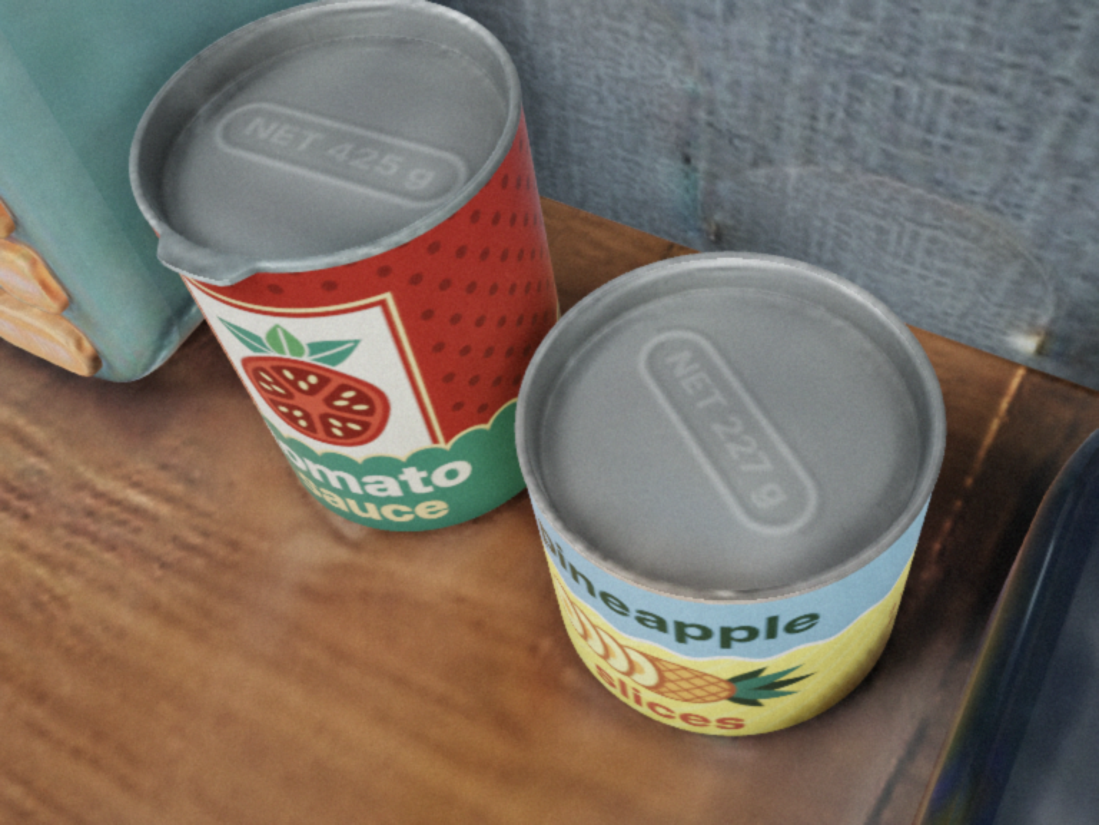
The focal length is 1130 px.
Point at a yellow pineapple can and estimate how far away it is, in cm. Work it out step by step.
Pixel: (760, 669)
Edge pixels: (561, 613), (895, 617)
Size in the image = √((895 - 561)² + (617 - 613)²) = 334 px
Physical size ≈ 5.6 cm
Distance from the camera = focal length × physical size / size in the image = 1130 × 5.6 / 334 = 18.9 cm
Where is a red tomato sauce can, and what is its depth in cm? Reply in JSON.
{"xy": [351, 361], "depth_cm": 18.7}
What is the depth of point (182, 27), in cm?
21.3
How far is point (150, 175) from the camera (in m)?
0.190
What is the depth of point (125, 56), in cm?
20.4
